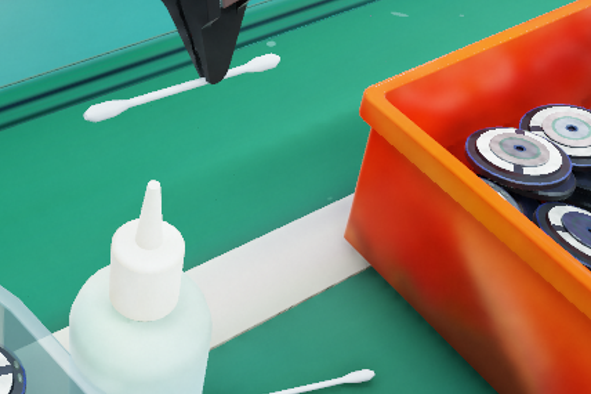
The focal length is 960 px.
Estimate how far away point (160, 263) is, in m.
0.318
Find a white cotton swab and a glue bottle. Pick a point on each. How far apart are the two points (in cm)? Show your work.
White cotton swab: at (113, 108), depth ≈ 28.0 cm
Glue bottle: at (131, 300), depth ≈ 32.6 cm
Gap across the image ≈ 6.6 cm
Depth gap = 32.6 − 28.0 = 4.6 cm
Straight-line distance = √(gap across the image² + depth gap²) = √(6.6² + 4.6²) = 8.0 cm
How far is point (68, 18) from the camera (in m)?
0.611
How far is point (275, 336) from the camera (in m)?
0.436
